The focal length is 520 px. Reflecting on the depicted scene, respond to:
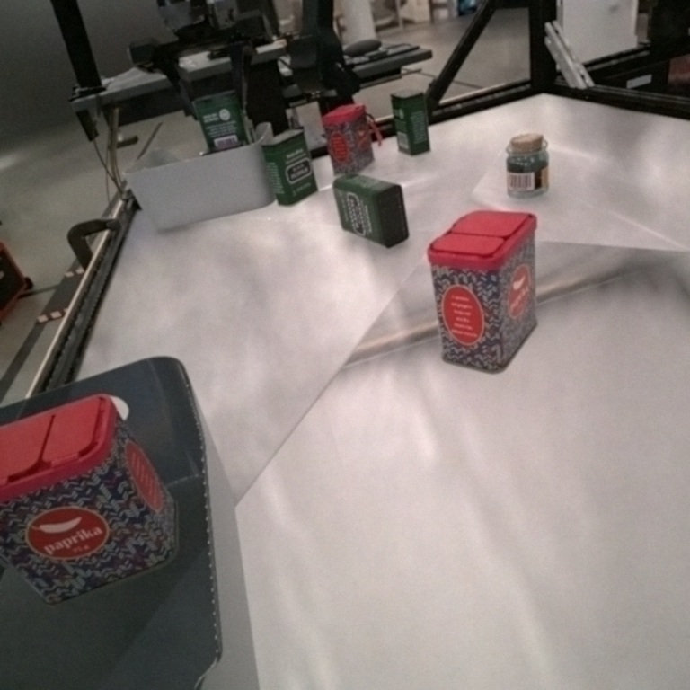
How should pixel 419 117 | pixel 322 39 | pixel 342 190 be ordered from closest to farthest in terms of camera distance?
pixel 342 190 < pixel 419 117 < pixel 322 39

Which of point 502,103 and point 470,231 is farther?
point 502,103

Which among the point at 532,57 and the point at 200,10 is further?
the point at 532,57

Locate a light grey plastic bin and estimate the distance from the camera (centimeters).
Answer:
[180,196], 68.9 centimeters

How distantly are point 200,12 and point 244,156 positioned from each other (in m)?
0.159

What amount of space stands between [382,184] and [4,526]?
1.307 ft

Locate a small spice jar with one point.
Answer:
[529,154]

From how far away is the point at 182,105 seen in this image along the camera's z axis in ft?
3.827

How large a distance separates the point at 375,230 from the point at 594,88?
522mm

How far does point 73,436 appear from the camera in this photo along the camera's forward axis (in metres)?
0.224

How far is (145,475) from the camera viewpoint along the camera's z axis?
0.837 feet

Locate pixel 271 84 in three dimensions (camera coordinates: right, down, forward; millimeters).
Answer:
(-157, -557, 1112)

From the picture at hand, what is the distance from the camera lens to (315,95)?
0.873 m

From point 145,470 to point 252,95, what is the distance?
105.0 centimetres

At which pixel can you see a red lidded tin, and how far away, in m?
(481, 287), 0.293 m

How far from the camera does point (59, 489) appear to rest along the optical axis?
0.218m

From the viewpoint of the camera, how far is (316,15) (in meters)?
0.778

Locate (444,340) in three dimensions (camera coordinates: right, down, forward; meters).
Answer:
(0.064, -0.003, 0.335)

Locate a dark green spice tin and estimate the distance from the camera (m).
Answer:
(356,199), 0.510 m

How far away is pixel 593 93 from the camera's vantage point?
0.781m

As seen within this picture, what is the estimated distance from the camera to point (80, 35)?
105.1cm
